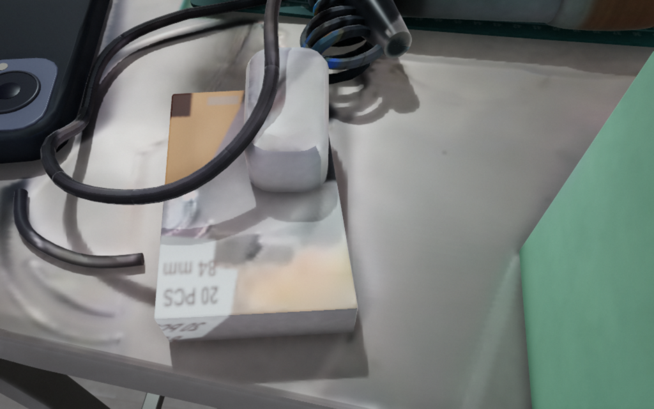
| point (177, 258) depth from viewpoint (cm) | 17 |
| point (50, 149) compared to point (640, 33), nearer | point (50, 149) |
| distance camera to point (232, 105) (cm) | 21 |
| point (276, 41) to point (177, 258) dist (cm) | 8 |
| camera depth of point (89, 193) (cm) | 17 |
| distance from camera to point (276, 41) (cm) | 18 |
